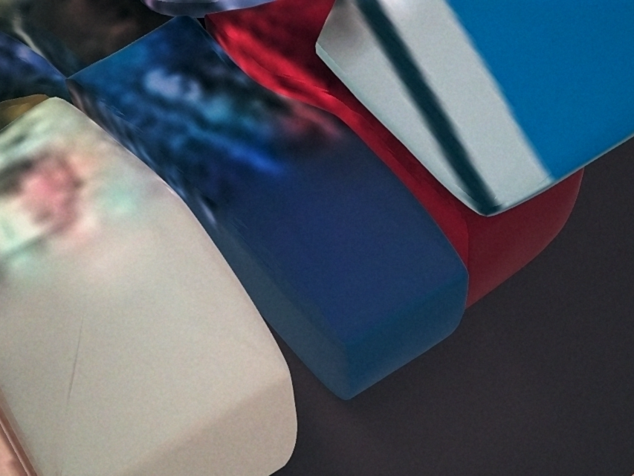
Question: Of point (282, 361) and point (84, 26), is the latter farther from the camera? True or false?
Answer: true

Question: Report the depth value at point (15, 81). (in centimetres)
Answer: 49 centimeters or so.

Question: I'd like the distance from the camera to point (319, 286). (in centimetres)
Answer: Somewhere near 41 centimeters.

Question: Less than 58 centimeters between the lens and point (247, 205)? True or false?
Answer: true

